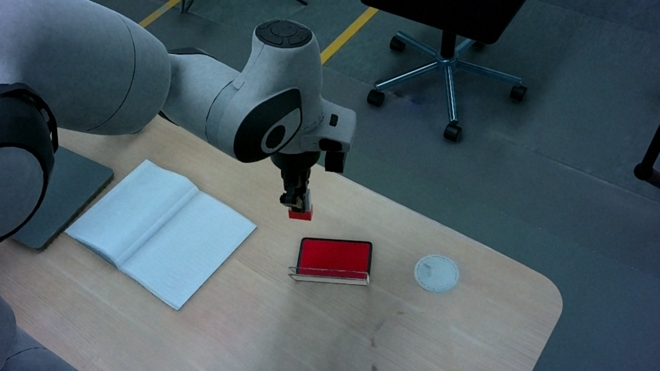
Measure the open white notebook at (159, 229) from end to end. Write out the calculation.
Actual size ≈ 21.4 cm
Edge pixels: (127, 276), (192, 183)
Size in pixels = √((192 - 127)² + (276 - 183)²) = 113 px
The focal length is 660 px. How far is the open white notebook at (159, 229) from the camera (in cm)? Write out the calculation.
Depth = focal length · actual size / size in pixels = 660 · 21.4 / 113 = 125.0 cm
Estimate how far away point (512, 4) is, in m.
1.95
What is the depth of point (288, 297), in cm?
111.7
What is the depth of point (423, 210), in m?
2.09
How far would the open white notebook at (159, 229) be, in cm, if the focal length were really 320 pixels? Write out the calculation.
Depth = focal length · actual size / size in pixels = 320 · 21.4 / 113 = 60.6 cm
